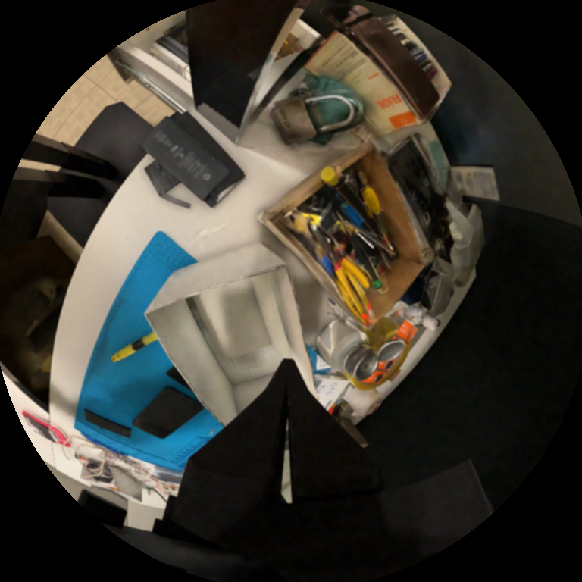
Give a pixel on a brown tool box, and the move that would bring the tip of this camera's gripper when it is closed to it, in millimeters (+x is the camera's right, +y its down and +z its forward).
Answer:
[402, 240], offset (142, -104, 122)

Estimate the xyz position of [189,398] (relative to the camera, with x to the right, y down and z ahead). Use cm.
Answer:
(-14.0, 14.8, 23.6)

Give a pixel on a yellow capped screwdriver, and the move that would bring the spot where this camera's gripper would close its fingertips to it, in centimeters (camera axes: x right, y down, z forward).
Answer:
(340, 185), offset (4.0, -12.2, 3.6)

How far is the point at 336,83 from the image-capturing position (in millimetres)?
137

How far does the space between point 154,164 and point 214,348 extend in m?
0.209

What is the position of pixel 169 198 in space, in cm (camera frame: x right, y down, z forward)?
(-11.4, -8.6, 15.7)

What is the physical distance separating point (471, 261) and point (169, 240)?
471 mm

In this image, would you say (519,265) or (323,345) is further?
(519,265)

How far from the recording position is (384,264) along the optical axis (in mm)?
256

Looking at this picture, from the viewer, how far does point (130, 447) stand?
23.7cm

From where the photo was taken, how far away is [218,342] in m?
0.221

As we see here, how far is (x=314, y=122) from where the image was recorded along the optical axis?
169mm

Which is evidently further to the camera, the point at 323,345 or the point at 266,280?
the point at 323,345

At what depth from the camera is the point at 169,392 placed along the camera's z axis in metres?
0.220

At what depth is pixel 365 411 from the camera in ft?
1.039

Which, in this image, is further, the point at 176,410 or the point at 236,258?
the point at 176,410

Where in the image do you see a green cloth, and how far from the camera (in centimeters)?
(323, 139), 18.1 centimeters

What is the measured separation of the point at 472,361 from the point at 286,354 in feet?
1.490

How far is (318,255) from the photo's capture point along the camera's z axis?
220 mm

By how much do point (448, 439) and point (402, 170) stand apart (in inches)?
20.18
